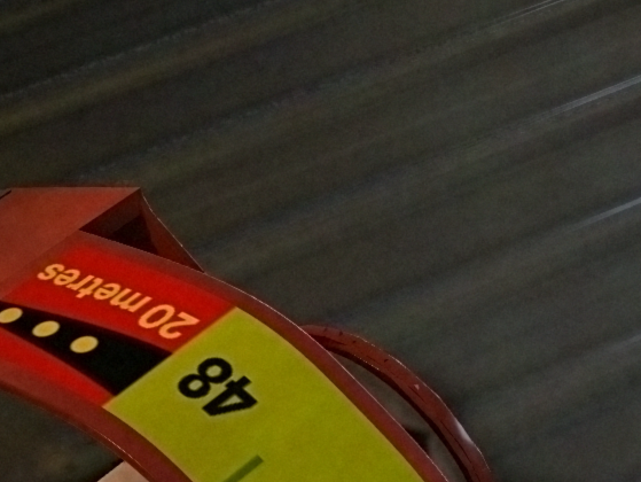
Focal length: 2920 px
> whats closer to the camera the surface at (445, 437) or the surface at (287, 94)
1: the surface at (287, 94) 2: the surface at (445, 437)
2
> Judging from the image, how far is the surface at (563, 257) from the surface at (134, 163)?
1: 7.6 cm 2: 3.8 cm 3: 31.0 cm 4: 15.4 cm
1
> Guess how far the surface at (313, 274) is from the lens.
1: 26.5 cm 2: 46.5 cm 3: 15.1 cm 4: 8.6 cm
2
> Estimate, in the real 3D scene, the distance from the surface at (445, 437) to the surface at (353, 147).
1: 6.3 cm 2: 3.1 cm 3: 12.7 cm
3
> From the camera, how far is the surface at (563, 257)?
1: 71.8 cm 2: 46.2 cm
2
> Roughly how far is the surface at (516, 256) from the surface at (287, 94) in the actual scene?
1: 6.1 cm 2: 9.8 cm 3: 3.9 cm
1
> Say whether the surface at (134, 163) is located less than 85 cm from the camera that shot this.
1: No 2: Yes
2
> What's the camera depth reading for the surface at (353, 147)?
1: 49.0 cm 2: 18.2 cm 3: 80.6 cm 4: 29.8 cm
1
